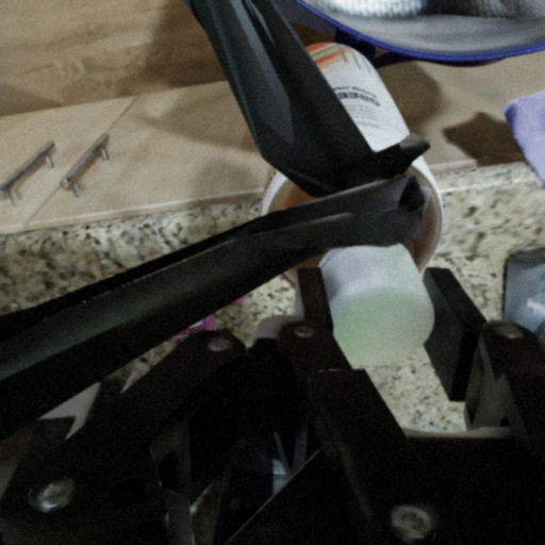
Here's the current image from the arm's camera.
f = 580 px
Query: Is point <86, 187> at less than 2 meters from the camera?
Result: Yes
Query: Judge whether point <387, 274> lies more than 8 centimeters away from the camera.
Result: Yes
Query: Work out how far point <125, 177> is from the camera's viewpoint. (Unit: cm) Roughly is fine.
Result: About 81 centimeters from the camera.
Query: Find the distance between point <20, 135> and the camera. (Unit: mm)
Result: About 1122 millimeters from the camera.
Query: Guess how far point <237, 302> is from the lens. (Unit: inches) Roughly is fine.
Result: About 25 inches.
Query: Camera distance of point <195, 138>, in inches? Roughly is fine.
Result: Estimated at 36 inches.
